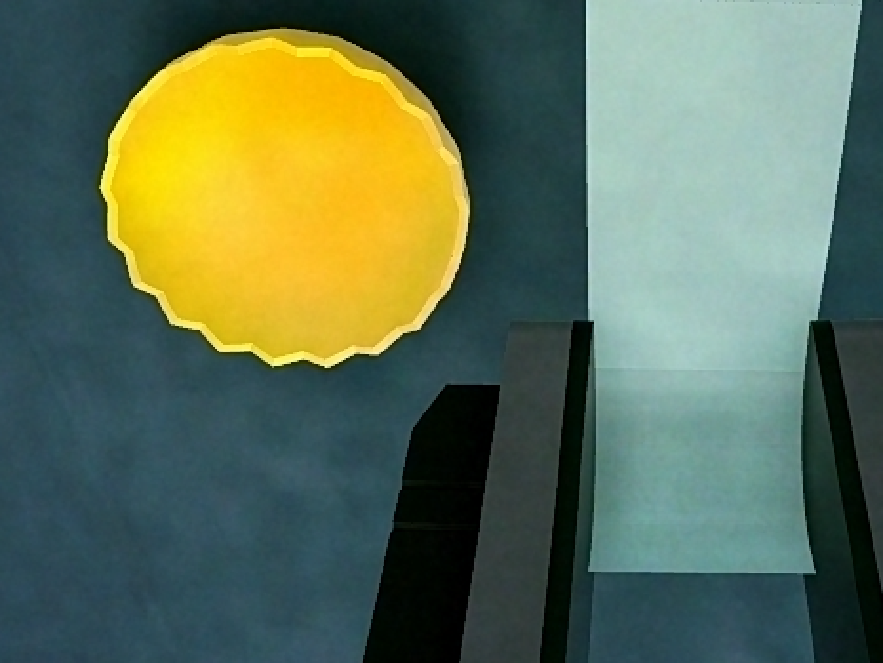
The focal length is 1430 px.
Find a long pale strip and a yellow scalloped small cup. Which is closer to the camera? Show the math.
Long pale strip: at (695, 160), depth ≈ 10.5 cm
Yellow scalloped small cup: at (332, 164), depth ≈ 20.7 cm
Compare the depths: 10.5 < 20.7
Answer: long pale strip
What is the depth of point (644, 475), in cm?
12.2
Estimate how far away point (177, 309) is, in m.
0.194
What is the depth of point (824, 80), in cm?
10.0
